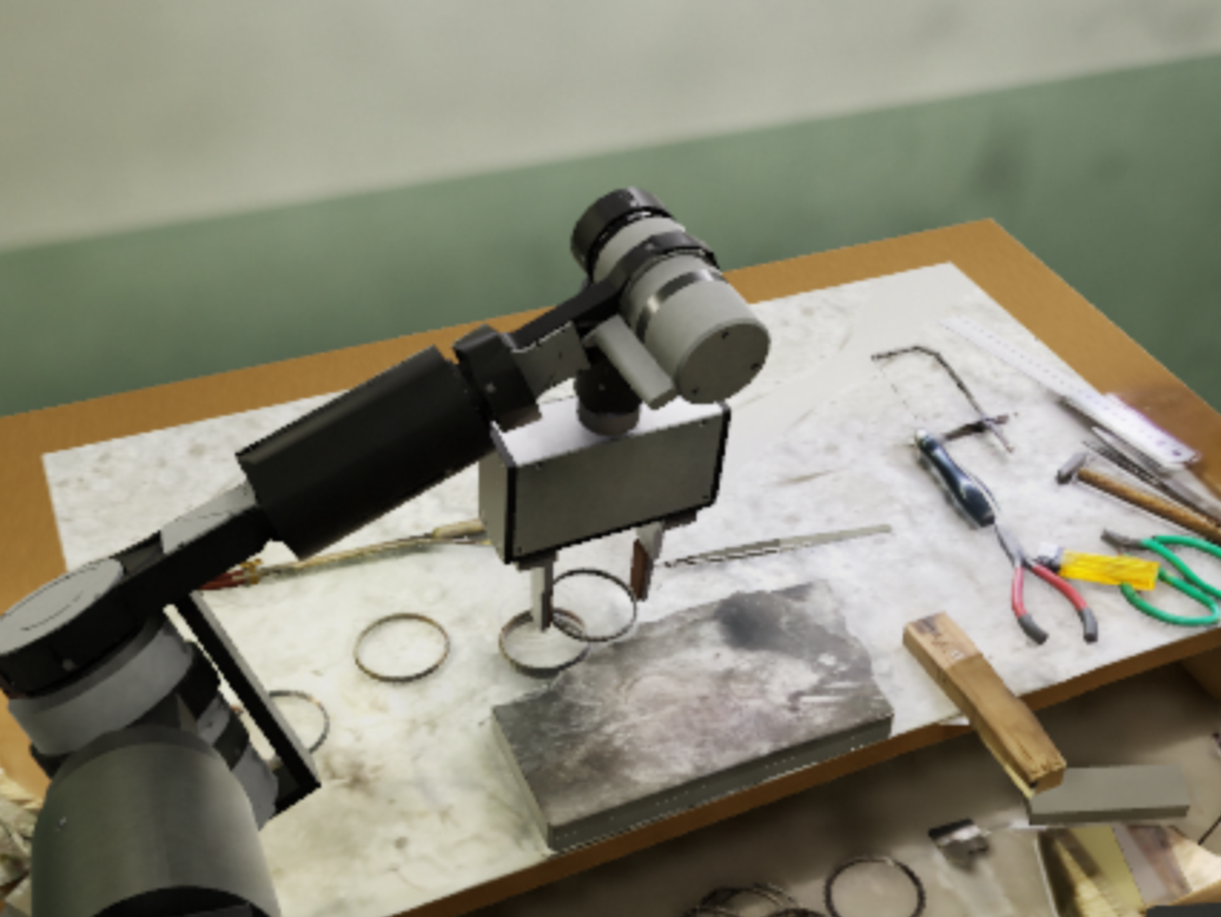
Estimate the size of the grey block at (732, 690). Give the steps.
Physical size ≈ 25.6 cm
Edge pixels: (510, 767), (865, 645)
Size in the image = √((865 - 510)² + (767 - 645)²) = 375 px
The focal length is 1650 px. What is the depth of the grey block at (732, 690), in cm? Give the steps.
Depth = focal length · physical size / size in the image = 1650 · 25.6 / 375 = 112.6 cm
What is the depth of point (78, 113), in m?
1.250
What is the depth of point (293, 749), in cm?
82.5
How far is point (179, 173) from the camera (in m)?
1.315
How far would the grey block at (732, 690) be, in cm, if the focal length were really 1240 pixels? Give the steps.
Depth = focal length · physical size / size in the image = 1240 · 25.6 / 375 = 84.7 cm
